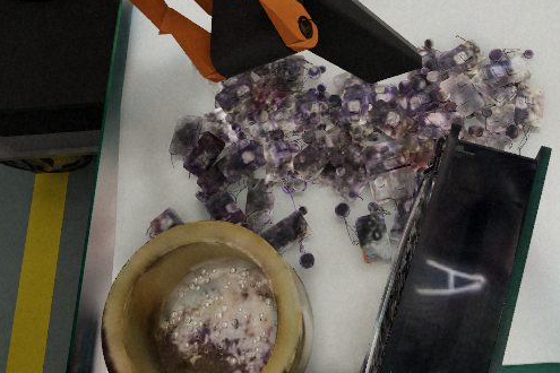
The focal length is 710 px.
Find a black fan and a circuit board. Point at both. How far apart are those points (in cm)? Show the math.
Black fan: pixel (474, 246), depth ≈ 24.7 cm
Circuit board: pixel (302, 118), depth ≈ 40.1 cm
Offset in the image plane ≈ 8.0 cm
Depth offset = 40.1 - 24.7 = 15.4 cm
Straight-line distance = sqrt(offset in the image plane^2 + depth offset^2) = sqrt(8.0^2 + 15.4^2) = 17.4 cm
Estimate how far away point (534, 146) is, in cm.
38.1
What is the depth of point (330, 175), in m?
0.39
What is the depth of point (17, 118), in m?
0.82
